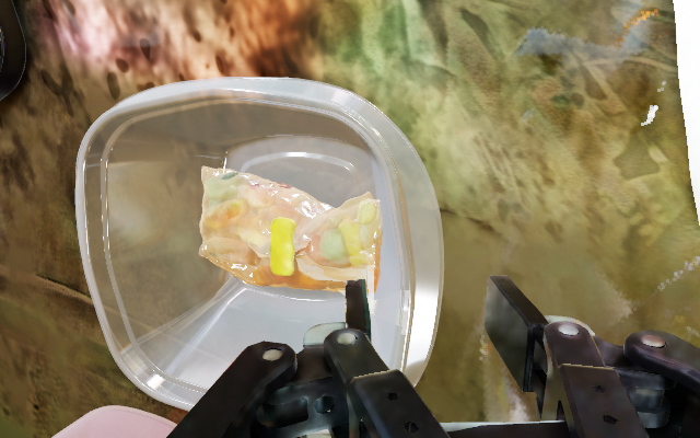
(1) Where along the depth axis is the spot at pixel (x=252, y=410), counting from the camera? Reply in plain English.
Solution: The spot at pixel (x=252, y=410) sits about 9.9 cm away.
(2) The spot at pixel (x=86, y=302) or the spot at pixel (x=689, y=24), which one's closer? Reply in plain English.
Solution: The nearer one is the spot at pixel (x=689, y=24).
(3) If I drew a straight line from the spot at pixel (x=252, y=410) to the spot at pixel (x=543, y=424), how long would it be? Reply in plain English.
Solution: roughly 5.9 cm
